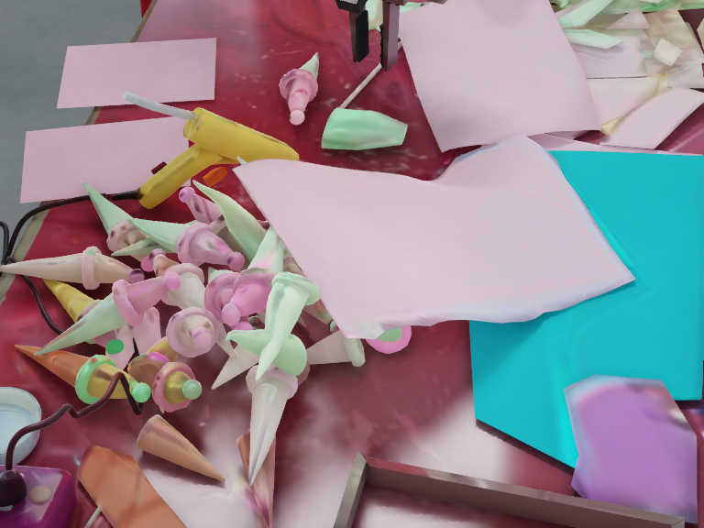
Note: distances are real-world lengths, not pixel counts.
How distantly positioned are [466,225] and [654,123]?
242mm

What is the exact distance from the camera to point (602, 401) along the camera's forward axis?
3.401 feet

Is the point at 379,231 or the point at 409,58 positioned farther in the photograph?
the point at 409,58

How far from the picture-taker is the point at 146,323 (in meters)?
1.093

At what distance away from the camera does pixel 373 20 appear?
1.442m

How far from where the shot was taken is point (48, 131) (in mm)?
1321

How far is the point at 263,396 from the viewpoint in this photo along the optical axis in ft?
3.244

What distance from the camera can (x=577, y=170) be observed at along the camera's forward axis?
1.247 metres

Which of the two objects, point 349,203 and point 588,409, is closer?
point 588,409

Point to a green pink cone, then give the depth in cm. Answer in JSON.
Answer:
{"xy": [130, 298], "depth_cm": 106.6}

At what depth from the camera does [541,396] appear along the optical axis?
1.052 metres

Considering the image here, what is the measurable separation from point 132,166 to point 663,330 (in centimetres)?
49.0

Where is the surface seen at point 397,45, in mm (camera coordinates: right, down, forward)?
(43, -206, 1347)

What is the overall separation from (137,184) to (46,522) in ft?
1.281

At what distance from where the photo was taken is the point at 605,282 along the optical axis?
1134 mm

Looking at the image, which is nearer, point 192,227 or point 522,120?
point 192,227

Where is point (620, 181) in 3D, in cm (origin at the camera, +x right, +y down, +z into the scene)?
(23.1, -7.1, 123.2)

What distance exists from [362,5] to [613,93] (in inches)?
9.87

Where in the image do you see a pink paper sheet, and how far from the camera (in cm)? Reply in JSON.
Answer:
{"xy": [470, 85], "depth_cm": 133.9}
